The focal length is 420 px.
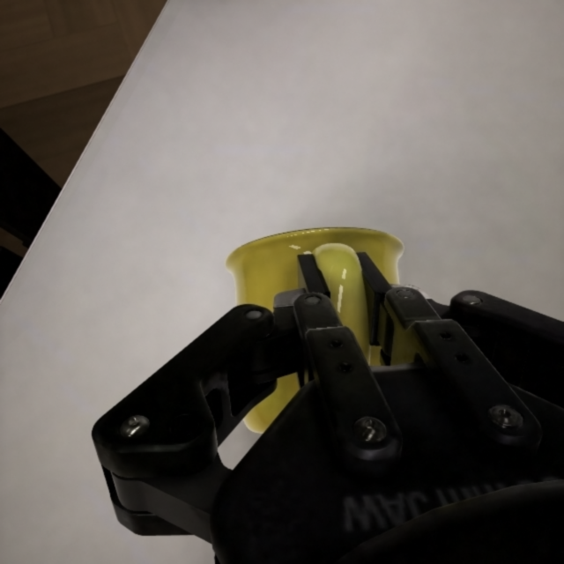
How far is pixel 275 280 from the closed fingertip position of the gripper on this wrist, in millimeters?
28

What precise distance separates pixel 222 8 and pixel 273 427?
381 mm

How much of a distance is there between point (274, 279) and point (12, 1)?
5.025ft

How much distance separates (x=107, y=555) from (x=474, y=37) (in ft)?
1.548

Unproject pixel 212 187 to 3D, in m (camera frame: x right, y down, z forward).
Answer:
(-0.052, -0.071, 0.316)

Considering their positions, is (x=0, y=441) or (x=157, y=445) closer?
(x=157, y=445)

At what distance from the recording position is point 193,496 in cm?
7.9

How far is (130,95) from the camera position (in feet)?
1.095

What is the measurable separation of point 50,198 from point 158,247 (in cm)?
28.1

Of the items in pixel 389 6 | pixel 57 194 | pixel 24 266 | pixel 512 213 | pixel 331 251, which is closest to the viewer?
pixel 331 251

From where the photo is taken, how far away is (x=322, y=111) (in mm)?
335

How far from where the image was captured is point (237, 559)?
0.064 meters

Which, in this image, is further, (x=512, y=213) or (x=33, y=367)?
(x=512, y=213)

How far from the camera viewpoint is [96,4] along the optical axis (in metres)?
1.232

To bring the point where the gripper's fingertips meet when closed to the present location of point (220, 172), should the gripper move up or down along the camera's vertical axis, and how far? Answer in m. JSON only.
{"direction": "up", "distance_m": 0.081}

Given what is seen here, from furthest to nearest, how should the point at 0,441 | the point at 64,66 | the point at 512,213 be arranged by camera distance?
1. the point at 64,66
2. the point at 512,213
3. the point at 0,441

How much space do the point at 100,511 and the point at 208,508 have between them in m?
0.230

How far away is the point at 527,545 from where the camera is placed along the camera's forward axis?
0.038 m

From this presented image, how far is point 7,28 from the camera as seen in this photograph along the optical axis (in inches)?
47.28

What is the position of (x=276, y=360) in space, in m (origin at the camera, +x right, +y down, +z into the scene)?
(-0.002, 0.023, 0.124)

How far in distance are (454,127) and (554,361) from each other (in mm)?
277

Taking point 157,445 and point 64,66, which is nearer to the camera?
point 157,445

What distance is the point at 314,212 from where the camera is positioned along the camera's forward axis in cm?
31.3

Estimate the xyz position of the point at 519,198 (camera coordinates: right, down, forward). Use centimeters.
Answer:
(18.1, -6.4, 32.1)

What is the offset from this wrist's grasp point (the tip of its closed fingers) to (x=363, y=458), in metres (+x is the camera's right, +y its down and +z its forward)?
(-0.007, 0.032, -0.104)

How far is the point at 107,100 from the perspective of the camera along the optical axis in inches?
45.42

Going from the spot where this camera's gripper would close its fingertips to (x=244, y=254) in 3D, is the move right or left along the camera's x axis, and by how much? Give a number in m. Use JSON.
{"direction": "left", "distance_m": 0.038}
